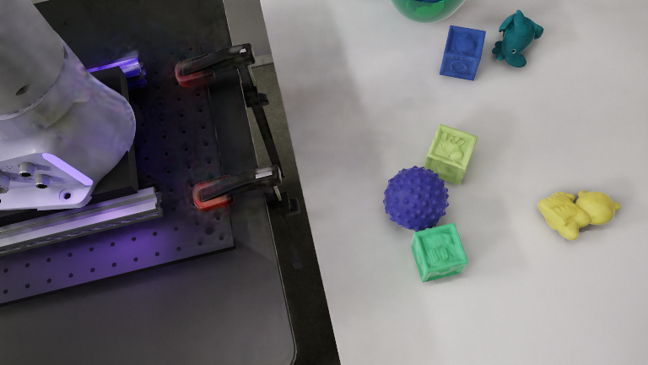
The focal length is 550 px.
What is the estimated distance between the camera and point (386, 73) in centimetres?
85.7

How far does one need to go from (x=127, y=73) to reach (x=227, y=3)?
0.775 meters

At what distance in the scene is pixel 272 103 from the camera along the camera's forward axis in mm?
1593

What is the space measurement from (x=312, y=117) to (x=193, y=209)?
261 millimetres

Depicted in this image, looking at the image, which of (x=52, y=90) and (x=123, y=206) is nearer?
(x=52, y=90)

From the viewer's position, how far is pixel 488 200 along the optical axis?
76.2 centimetres

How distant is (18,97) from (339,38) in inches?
20.51

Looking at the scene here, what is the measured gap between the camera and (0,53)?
0.450 metres

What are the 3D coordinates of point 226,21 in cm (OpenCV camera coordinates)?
(-13.9, -22.9, 78.2)

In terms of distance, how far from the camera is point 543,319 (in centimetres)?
69.3

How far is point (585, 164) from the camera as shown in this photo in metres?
0.775

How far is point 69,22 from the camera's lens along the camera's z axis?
2.632 feet

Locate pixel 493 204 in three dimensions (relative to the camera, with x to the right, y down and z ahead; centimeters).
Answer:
(23.4, 3.1, 75.9)

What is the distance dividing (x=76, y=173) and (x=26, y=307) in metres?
0.178

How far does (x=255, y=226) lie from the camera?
653 mm

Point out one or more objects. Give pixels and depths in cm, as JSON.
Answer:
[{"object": "teal toy", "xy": [524, 29], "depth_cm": 81.5}, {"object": "blue cube", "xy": [459, 51], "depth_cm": 80.3}, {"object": "purple ball", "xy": [413, 186], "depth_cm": 68.7}, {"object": "light green cube", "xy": [444, 147], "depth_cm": 74.2}]

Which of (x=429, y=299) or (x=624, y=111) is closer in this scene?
(x=429, y=299)

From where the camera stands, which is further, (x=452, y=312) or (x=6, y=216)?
(x=452, y=312)
